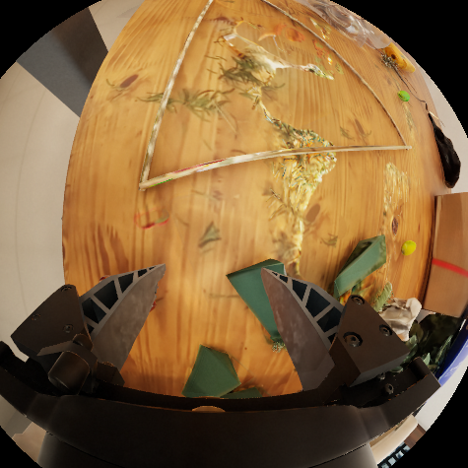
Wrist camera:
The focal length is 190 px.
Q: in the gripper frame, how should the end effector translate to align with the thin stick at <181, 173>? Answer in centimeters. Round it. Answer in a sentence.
I'd say 2 centimeters to the left and 6 centimeters up.
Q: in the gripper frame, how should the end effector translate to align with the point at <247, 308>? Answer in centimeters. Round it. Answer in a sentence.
I'd say 3 centimeters to the right and 6 centimeters down.
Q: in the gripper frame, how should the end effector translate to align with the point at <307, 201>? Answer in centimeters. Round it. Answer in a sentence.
I'd say 9 centimeters to the right and 4 centimeters up.
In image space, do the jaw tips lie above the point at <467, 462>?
Yes.
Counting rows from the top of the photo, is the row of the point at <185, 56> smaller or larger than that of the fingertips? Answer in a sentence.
The row number is smaller for the point at <185, 56>.
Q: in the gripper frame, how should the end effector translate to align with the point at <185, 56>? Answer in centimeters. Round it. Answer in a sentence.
I'd say 3 centimeters to the left and 20 centimeters up.
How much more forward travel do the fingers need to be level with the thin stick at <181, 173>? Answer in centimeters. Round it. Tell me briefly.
About 4 centimeters.
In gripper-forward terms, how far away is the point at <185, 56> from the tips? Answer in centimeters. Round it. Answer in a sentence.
It's 9 centimeters.
